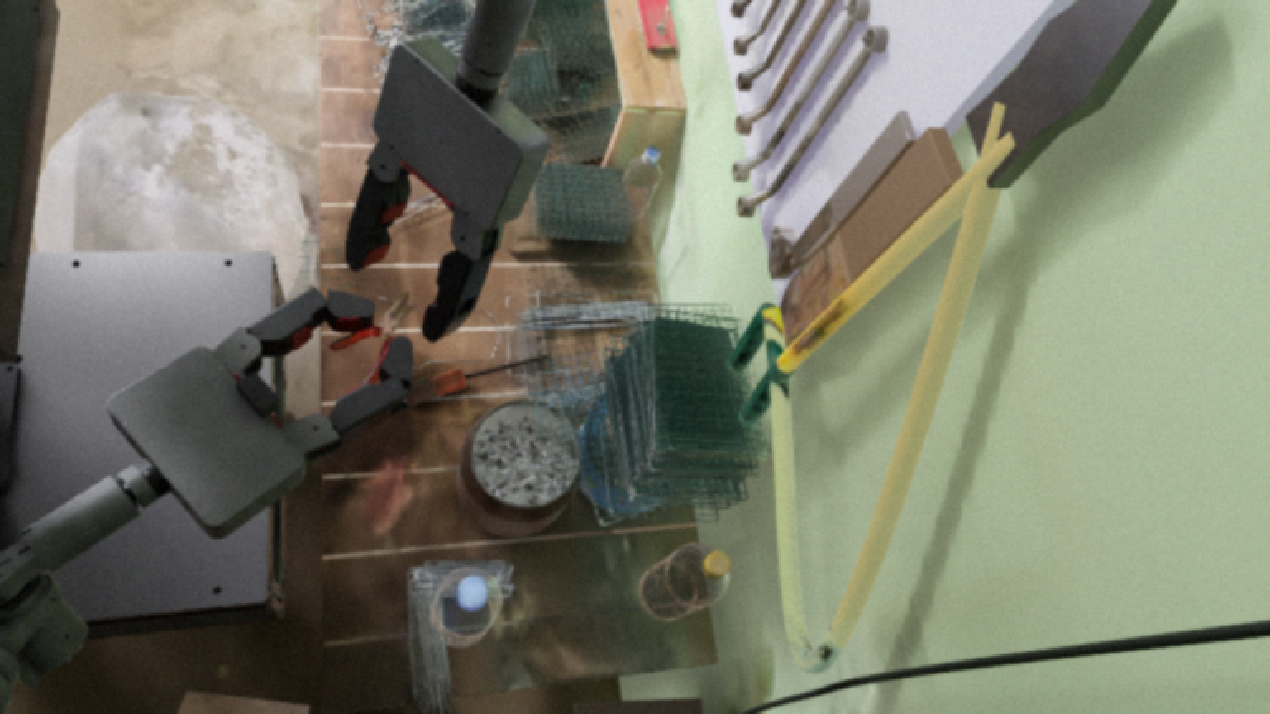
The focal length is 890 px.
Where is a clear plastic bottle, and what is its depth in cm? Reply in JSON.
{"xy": [450, 627], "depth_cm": 88.0}
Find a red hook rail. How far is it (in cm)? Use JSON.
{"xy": [654, 38], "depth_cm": 116.2}
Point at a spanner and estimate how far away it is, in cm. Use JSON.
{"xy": [740, 171], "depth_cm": 87.9}
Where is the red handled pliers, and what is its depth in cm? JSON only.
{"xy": [386, 323], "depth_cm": 105.8}
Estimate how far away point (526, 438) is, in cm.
105.7
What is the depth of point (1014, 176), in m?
0.523
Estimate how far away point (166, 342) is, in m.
1.243
